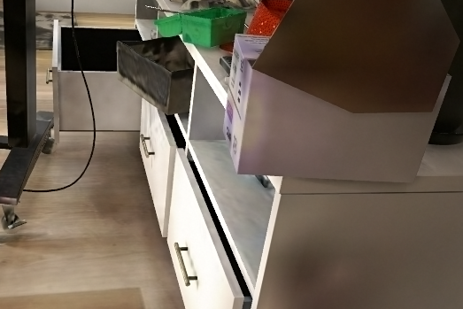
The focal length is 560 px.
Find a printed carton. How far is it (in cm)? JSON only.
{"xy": [382, 96], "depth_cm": 66.6}
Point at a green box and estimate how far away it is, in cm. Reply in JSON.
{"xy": [208, 27], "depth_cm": 114.8}
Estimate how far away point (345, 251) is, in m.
0.80
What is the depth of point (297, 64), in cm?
63.9
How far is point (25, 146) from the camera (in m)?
1.67
